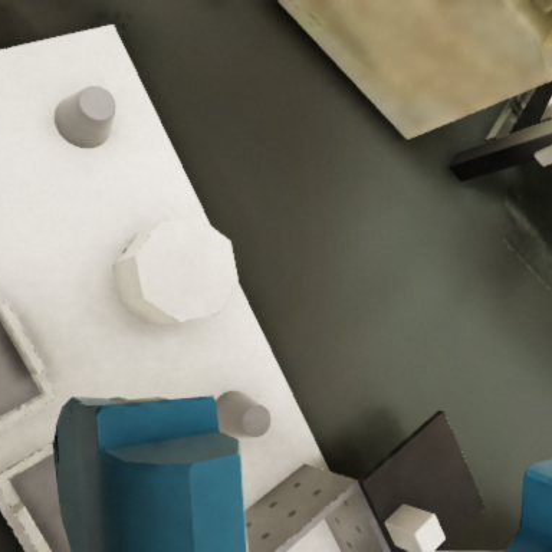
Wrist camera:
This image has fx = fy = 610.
the surface at (304, 204) lateral offset relative to the gripper:
Left 4 cm
the surface at (170, 301) forward separation from the gripper tips along the gripper's pointing direction:
7 cm
lateral correction for the surface at (245, 190):
Left
fingertips to the surface at (245, 190) along approach axis:
15 cm
TCP lateral offset to the surface at (170, 301):
Left 8 cm
